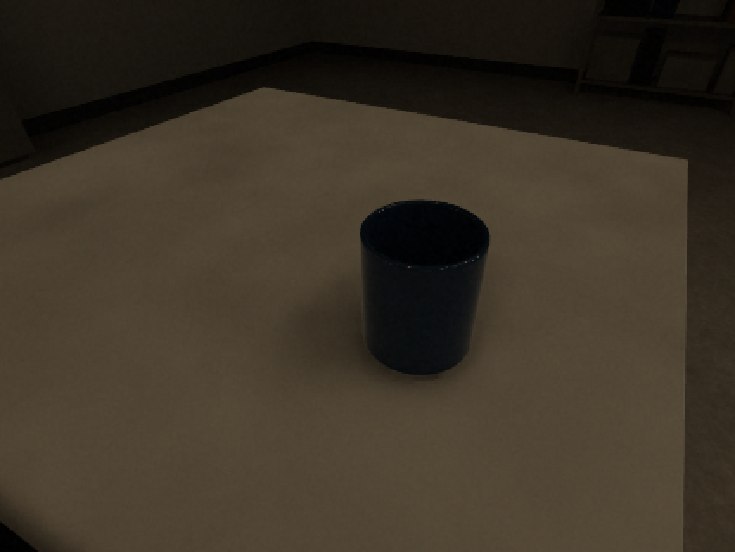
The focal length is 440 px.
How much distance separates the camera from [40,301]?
1.204 ft

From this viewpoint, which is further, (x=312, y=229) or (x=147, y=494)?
(x=312, y=229)

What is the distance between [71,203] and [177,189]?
4.47 inches

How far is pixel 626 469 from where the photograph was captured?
0.802 ft

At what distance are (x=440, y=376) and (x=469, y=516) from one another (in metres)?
0.091

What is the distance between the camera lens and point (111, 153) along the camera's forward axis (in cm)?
61.7

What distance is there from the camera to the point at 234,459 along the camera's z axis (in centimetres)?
25.5

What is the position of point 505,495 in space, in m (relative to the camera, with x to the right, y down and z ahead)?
(0.074, 0.118, 0.235)

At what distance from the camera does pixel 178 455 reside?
257 mm

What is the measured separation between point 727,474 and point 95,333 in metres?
1.256

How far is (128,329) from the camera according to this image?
339 mm

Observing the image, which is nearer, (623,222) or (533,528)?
(533,528)

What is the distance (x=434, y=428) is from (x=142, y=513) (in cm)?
16.5

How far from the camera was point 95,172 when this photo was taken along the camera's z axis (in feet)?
1.862

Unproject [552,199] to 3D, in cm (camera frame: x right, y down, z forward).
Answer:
(21.2, -8.7, 49.2)

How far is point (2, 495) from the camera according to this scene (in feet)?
0.792

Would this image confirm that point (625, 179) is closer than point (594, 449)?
No
